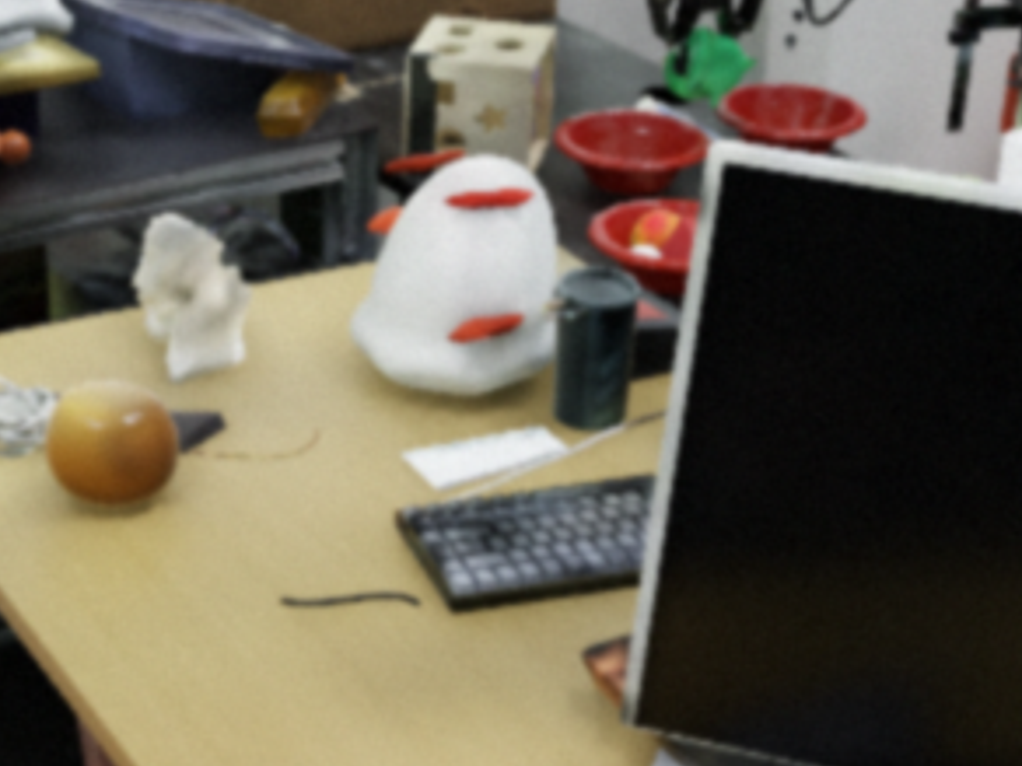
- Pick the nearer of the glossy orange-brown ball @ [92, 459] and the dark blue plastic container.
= glossy orange-brown ball
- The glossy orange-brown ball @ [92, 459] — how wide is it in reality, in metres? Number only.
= 0.11
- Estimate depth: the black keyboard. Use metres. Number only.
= 2.04
